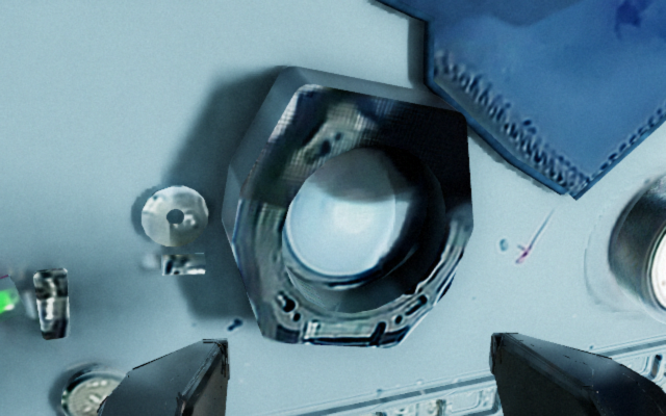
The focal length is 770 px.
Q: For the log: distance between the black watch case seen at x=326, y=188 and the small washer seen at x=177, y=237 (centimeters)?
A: ~2.6cm
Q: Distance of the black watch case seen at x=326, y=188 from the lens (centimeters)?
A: ~12.9cm
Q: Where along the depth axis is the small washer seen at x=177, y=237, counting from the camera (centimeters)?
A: ~12.7cm
